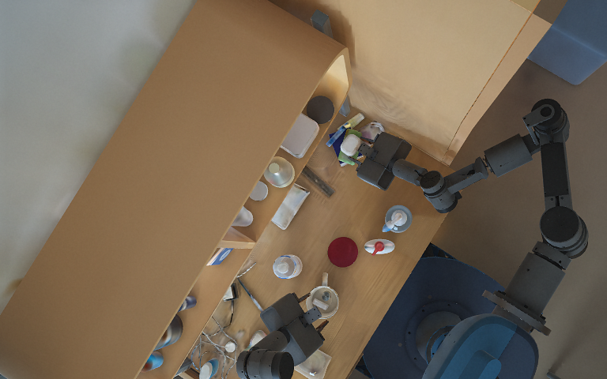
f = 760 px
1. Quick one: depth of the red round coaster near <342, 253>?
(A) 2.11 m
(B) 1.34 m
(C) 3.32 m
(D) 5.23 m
(A) 2.11 m
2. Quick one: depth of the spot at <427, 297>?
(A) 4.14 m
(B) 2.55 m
(B) 2.55 m
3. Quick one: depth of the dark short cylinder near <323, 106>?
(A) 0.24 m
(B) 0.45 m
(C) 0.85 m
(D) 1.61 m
(D) 1.61 m
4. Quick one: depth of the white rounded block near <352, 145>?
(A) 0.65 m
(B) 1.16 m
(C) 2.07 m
(C) 2.07 m
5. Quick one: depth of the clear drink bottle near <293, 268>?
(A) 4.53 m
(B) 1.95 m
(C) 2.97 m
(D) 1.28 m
(B) 1.95 m
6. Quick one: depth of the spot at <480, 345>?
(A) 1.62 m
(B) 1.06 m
(A) 1.62 m
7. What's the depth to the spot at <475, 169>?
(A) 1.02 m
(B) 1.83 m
(B) 1.83 m
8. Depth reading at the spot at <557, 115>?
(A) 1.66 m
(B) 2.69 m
(A) 1.66 m
